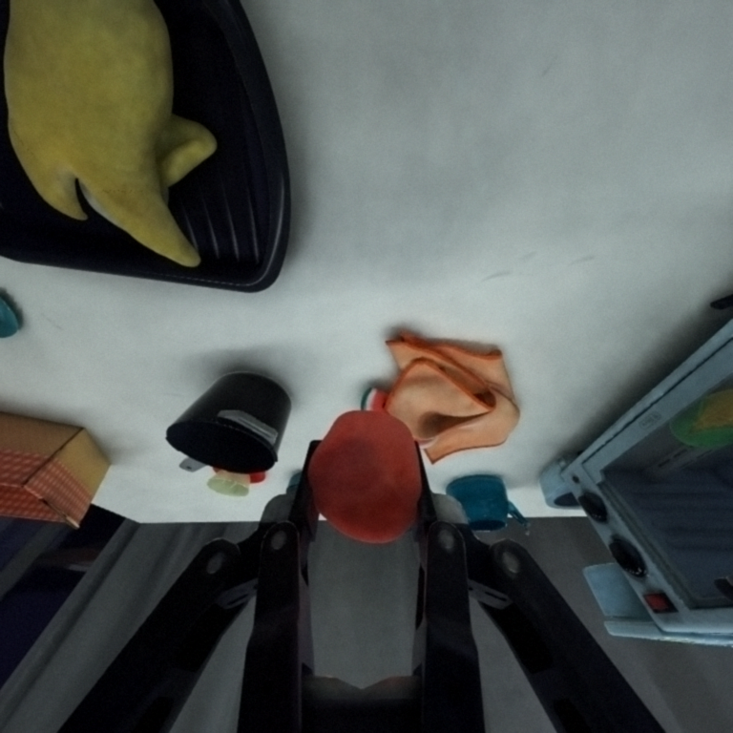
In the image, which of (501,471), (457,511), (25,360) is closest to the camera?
(457,511)

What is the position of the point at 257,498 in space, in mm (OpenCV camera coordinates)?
(-282, 342, 564)

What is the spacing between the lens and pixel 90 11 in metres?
0.085

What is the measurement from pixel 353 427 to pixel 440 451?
0.327 m

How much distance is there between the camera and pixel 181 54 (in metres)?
0.124

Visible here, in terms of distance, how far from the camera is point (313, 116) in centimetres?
14.0

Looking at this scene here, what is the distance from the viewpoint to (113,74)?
0.307 ft

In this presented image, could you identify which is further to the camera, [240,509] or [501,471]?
[240,509]

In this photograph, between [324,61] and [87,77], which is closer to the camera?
[87,77]

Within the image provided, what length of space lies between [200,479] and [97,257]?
502mm

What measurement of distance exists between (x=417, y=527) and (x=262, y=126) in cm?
21.4

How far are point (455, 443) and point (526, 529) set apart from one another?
26.5cm

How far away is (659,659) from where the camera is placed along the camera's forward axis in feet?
1.819

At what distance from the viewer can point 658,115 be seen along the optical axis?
5.37 inches

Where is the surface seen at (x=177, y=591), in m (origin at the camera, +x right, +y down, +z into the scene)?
(-0.054, 0.065, 0.063)

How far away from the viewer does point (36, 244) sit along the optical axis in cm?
16.9

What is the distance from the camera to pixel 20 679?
592mm

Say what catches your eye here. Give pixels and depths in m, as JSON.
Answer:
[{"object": "banana plush toy", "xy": [61, 95], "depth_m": 0.096}, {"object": "black pot", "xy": [258, 408], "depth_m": 0.242}, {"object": "orange cloth", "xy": [432, 391], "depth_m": 0.258}, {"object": "teal kettle", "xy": [481, 493], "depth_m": 0.421}, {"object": "red toy fruit", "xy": [377, 504], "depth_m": 0.076}]
